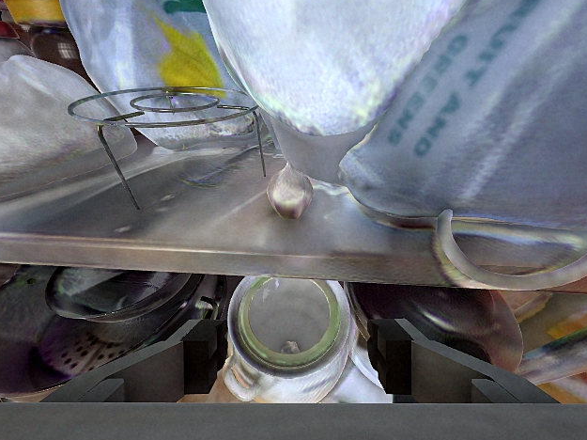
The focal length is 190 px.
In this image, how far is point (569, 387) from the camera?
276mm

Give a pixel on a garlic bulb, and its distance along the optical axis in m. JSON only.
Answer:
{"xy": [286, 200], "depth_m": 0.151}

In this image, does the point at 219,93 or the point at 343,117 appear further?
the point at 219,93

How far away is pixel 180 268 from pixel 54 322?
0.40m

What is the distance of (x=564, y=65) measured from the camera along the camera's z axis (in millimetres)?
81

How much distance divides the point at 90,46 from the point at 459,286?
17.32 inches

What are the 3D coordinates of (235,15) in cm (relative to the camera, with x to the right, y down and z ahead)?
(-3.0, -10.5, 10.2)

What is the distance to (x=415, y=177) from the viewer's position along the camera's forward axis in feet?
0.45

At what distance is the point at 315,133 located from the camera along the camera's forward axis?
5.53 inches

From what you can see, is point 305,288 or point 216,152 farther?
point 305,288

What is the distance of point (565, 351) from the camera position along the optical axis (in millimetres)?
249

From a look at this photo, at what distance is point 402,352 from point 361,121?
12.5 cm

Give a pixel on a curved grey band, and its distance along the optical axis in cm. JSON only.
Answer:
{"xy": [520, 283], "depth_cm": 10.3}

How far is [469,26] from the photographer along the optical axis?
0.10m

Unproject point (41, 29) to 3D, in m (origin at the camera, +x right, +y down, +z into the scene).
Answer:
(-0.316, -0.238, 0.250)

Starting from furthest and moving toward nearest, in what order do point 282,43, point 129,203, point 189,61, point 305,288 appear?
point 305,288, point 189,61, point 129,203, point 282,43

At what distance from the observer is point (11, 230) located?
0.534ft

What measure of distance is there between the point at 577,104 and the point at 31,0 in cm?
49.4

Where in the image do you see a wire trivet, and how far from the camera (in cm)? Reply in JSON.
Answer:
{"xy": [174, 110], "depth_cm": 16.2}

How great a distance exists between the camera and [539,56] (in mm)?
83
